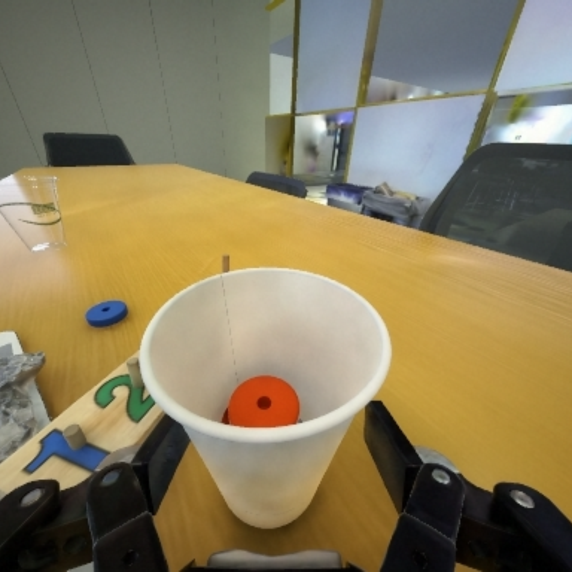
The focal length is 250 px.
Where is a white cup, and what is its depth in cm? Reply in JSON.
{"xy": [282, 474], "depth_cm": 8.0}
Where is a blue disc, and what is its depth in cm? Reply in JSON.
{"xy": [112, 315], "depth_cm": 25.5}
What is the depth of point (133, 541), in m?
0.055
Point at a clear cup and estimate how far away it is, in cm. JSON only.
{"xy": [33, 212], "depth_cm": 37.7}
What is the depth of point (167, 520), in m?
0.126
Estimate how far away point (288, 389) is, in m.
0.138
